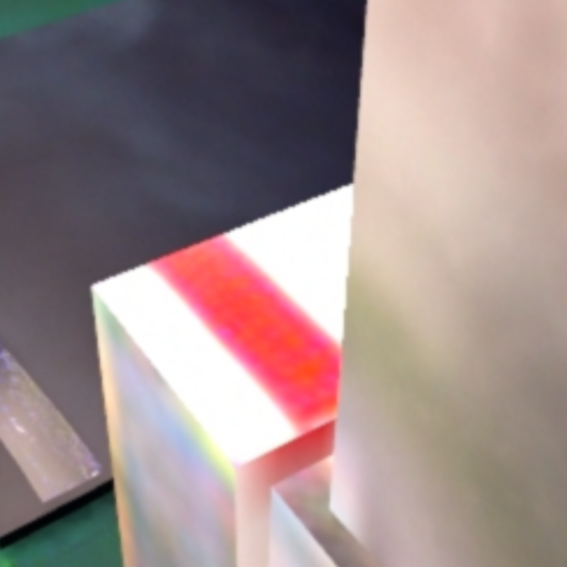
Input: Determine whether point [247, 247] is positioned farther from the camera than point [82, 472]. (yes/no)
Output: No.
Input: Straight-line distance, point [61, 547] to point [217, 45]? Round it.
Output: 44 centimetres.
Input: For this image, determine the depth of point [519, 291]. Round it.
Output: 13 centimetres.
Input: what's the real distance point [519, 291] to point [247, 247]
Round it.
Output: 13 centimetres.
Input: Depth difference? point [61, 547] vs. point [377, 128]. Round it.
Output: 36 centimetres.
